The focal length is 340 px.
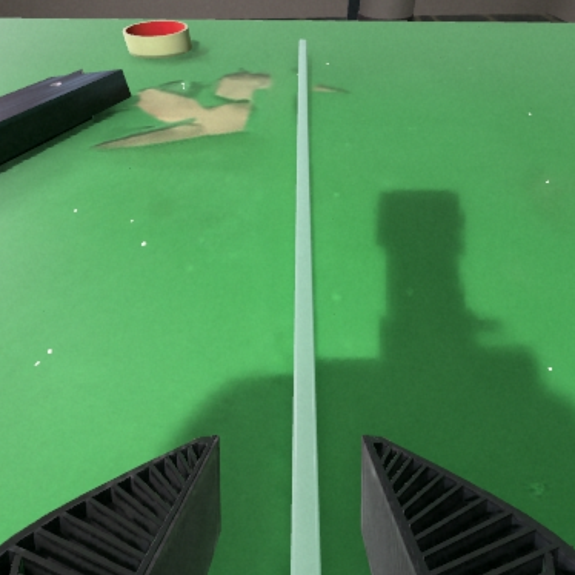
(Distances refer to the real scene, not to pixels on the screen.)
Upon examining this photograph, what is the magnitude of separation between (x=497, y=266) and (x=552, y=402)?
0.274 ft

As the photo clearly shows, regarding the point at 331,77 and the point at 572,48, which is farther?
the point at 572,48

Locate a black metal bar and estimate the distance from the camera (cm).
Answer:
(59, 109), 30.5 cm

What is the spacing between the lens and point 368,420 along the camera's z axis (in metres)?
0.132

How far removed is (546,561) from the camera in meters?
0.041

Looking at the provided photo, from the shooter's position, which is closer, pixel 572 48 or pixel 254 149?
pixel 254 149

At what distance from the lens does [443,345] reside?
0.512 feet

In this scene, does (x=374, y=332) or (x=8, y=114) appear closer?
(x=374, y=332)

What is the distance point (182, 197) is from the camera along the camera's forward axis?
9.79 inches

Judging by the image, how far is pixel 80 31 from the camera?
1.833 ft

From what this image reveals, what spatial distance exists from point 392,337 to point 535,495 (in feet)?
0.265

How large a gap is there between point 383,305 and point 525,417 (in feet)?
0.258

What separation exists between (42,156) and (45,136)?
18mm

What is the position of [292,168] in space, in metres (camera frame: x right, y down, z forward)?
(0.005, -0.090, 0.273)

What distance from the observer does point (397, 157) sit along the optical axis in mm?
281

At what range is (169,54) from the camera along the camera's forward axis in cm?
46.1

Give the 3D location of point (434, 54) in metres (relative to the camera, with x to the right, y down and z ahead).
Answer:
(0.190, -0.294, 0.461)

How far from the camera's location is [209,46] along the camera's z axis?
0.497 m

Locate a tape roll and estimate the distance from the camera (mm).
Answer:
(159, 45), 451 mm
